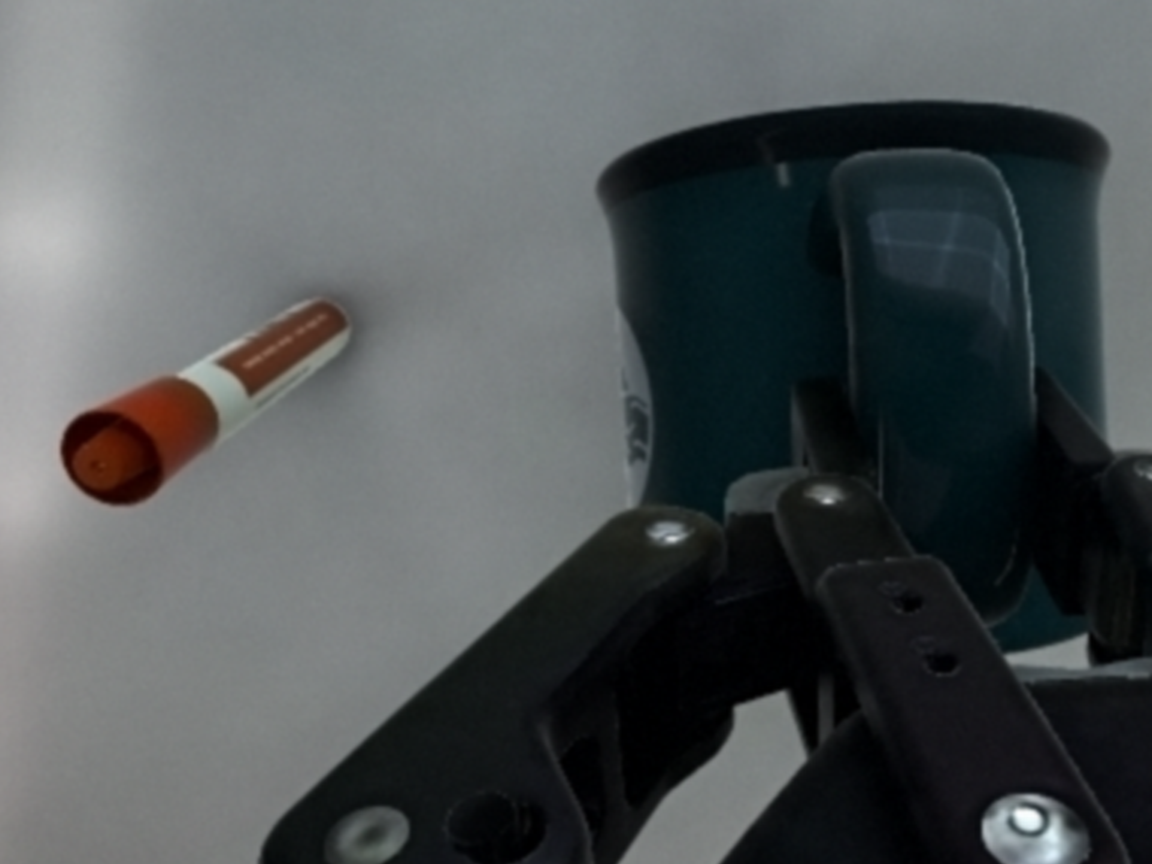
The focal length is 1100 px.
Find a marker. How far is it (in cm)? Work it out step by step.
Pixel: (234, 371)
Edges: (245, 336), (284, 393)
Apparent size = √((284 - 245)² + (393 - 336)²) = 69 px
True size ≈ 1.6 cm
Distance = focal length × true size / apparent size = 1100 × 1.6 / 69 = 25.5 cm
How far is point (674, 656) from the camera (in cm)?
11.8
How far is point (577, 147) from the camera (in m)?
0.302
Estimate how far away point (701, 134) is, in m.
0.189
